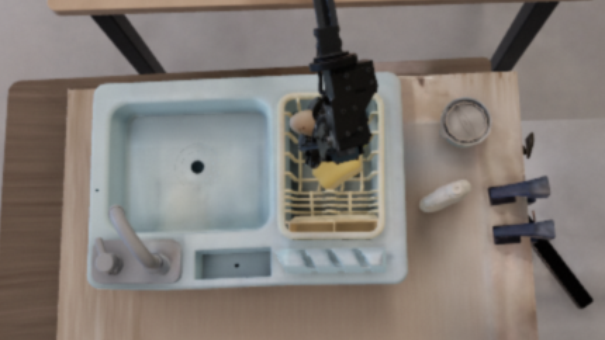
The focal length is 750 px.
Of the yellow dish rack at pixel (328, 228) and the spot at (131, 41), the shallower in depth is the yellow dish rack at pixel (328, 228).
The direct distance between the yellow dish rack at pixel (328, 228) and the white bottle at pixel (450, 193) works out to 158 millimeters.
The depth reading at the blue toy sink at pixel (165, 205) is 986 millimeters.
